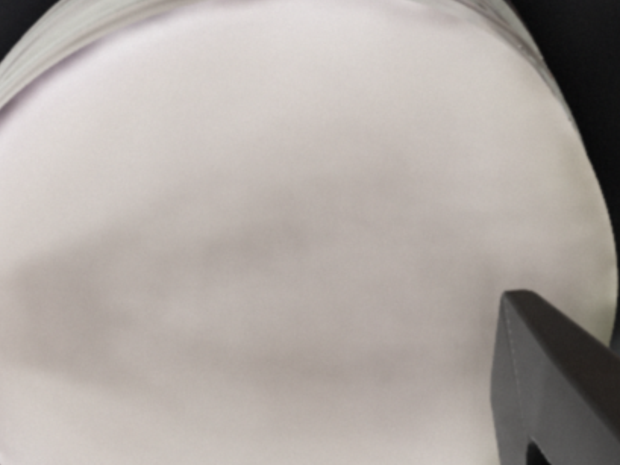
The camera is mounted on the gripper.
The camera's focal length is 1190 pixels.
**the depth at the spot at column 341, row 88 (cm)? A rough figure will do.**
11 cm.

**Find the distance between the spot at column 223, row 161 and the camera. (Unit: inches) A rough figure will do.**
4 in.

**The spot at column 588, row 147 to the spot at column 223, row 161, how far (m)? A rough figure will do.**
0.05 m.

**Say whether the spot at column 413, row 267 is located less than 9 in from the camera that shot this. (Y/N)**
Y.

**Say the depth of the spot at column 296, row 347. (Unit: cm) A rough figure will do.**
13 cm.

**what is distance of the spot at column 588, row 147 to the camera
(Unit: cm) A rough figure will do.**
14 cm.

